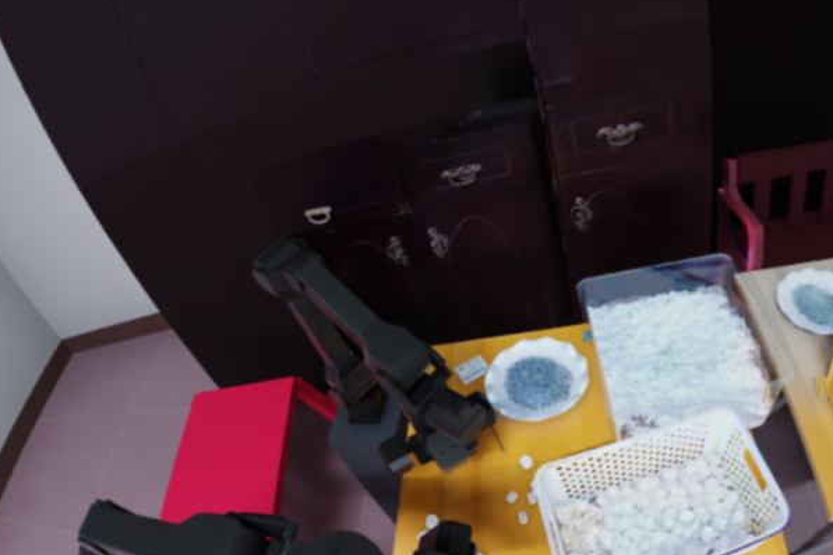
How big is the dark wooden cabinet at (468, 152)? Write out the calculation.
True size ~ 34.1 cm
Edges: (389, 169), (535, 139)
Size in pixels = sqrt((535 - 389)**2 + (169 - 139)**2) = 149 px
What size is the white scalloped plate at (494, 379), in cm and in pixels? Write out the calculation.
True size ~ 19.1 cm
Edges: (484, 379), (588, 379)
Size in pixels = 588 - 484 = 104 px
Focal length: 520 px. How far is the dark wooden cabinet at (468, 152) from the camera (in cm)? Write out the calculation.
Distance from the camera = focal length * true size / size in pixels = 520 * 34.1 / 149 = 119.0 cm
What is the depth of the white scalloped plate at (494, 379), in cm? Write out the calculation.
Distance from the camera = focal length * true size / size in pixels = 520 * 19.1 / 104 = 95.5 cm
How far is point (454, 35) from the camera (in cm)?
97.1
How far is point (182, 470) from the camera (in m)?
1.12
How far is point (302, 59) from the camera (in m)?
1.00
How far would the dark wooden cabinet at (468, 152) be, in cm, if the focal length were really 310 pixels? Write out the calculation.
Distance from the camera = focal length * true size / size in pixels = 310 * 34.1 / 149 = 70.9 cm
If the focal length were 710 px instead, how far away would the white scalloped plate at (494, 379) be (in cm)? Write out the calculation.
Distance from the camera = focal length * true size / size in pixels = 710 * 19.1 / 104 = 130.4 cm
